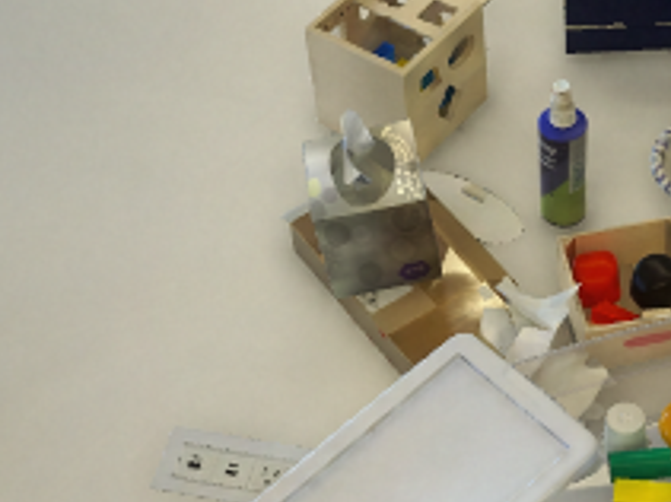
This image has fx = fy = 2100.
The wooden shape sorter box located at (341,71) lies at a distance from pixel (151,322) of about 1.1 ft.
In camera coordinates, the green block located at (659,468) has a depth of 6.5 ft.
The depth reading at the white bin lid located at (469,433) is 6.2 ft.
